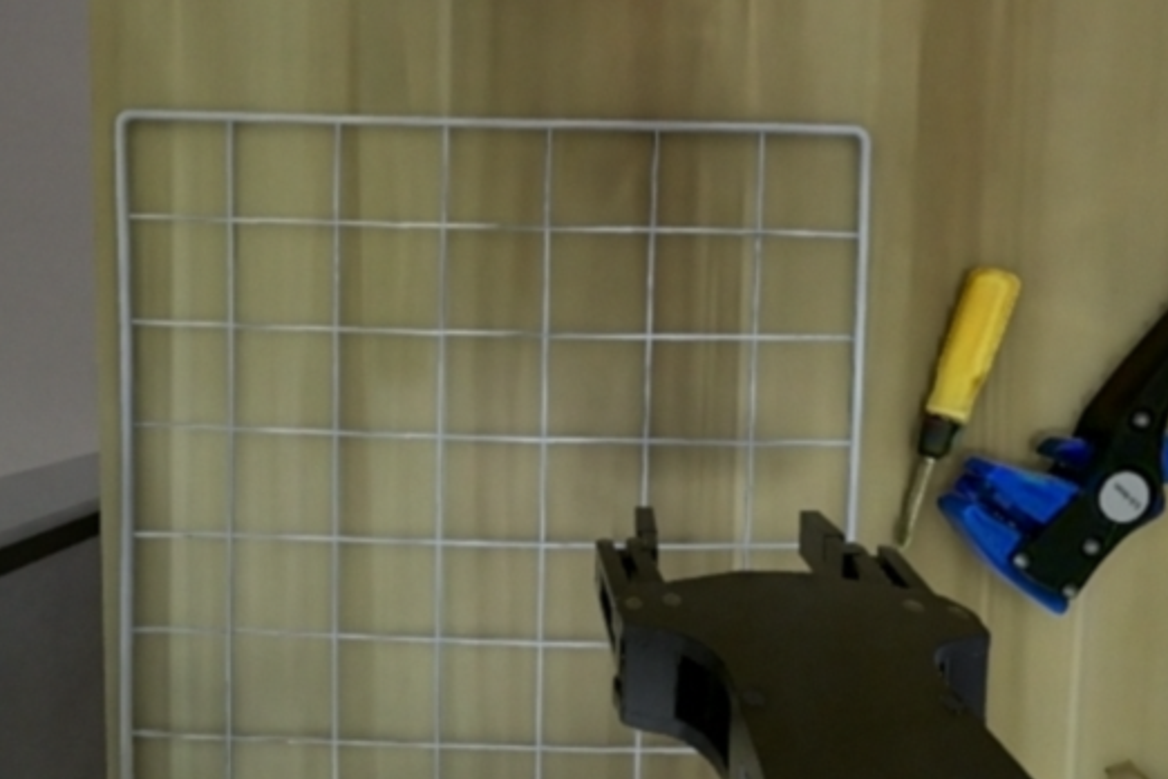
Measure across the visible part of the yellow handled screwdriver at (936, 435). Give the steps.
True size ≈ 13.1 cm
Edges: (897, 541), (998, 271)
Size in the image = √((998 − 897)² + (541 − 271)²) = 288 px
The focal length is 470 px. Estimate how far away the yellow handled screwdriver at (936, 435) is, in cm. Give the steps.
Distance = focal length × true size / size in the image = 470 × 13.1 / 288 = 21.4 cm
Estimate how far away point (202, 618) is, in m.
0.230
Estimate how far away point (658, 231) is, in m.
0.222
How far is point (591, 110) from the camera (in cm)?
22.3
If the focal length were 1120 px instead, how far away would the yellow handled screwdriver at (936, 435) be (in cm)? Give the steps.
Distance = focal length × true size / size in the image = 1120 × 13.1 / 288 = 50.9 cm
